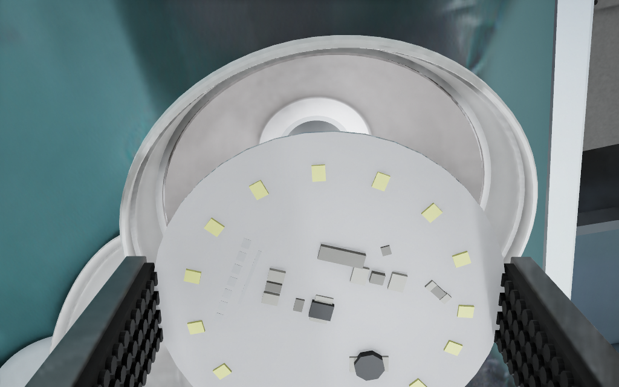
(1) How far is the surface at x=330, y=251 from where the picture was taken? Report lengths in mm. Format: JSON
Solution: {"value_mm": 131}
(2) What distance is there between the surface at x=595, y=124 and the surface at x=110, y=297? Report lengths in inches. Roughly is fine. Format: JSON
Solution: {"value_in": 29}
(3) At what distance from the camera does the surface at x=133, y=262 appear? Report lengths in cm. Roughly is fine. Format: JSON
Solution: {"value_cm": 13}
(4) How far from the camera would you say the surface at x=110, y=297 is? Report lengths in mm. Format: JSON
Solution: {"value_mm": 119}
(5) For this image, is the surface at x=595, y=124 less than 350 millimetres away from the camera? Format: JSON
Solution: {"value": false}
